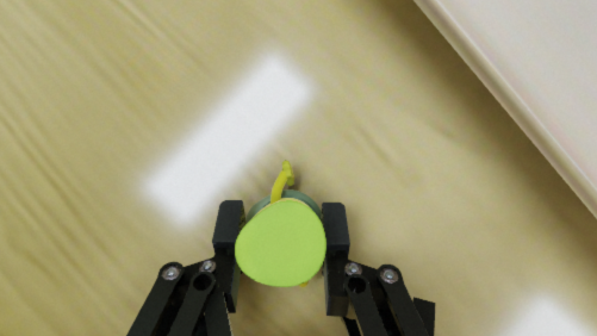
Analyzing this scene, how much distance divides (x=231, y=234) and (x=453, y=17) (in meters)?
0.093

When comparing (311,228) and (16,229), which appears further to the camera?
(16,229)

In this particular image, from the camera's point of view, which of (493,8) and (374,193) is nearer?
(493,8)

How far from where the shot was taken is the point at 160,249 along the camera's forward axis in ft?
0.510

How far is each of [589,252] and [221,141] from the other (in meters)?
0.160

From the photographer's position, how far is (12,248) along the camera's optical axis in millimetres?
156

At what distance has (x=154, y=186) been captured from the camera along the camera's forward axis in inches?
6.18

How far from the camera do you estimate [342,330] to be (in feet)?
0.503

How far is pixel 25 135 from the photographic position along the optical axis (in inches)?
6.24

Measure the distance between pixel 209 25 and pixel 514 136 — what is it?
0.139 metres

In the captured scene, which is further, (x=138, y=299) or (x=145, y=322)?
(x=138, y=299)

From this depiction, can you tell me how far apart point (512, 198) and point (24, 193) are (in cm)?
20.6

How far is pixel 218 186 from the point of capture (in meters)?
0.157

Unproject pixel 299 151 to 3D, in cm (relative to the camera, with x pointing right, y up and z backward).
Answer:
(0.0, 0.7, -15.8)

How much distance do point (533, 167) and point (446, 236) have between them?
47mm

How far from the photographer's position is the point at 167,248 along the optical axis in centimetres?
15.5

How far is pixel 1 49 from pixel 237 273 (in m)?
0.145

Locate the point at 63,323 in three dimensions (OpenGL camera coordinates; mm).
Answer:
(-97, -65, -154)

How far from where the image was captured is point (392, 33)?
0.160 meters

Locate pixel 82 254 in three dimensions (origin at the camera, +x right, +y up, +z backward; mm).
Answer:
(-90, -36, -155)

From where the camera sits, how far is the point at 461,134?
15.8 cm
